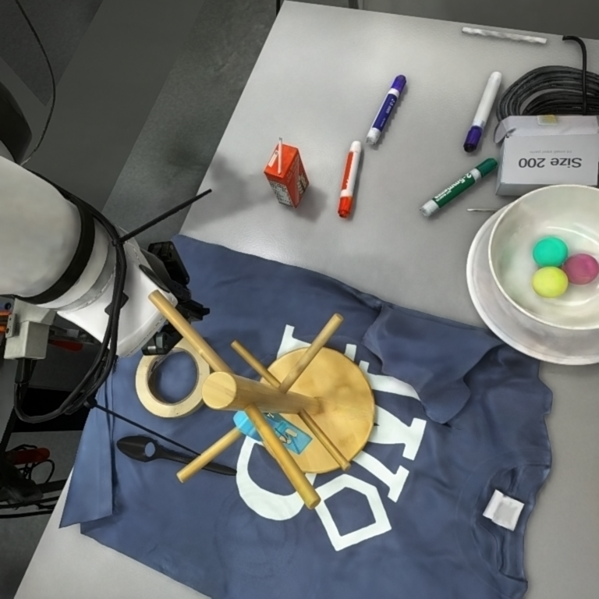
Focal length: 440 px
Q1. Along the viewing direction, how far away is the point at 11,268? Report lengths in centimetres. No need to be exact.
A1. 28 centimetres

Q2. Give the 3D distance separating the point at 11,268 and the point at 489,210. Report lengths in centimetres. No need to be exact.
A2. 57 centimetres

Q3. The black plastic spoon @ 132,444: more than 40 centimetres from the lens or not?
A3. yep

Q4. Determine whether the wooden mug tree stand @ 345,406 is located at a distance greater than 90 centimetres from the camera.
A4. nope

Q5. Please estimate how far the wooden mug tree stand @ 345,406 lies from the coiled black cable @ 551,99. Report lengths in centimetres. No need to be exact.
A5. 53 centimetres

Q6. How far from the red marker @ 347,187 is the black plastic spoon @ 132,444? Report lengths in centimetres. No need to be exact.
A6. 48 centimetres

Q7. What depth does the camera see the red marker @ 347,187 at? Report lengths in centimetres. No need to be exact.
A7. 65 centimetres

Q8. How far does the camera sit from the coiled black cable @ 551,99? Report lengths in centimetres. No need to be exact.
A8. 63 centimetres

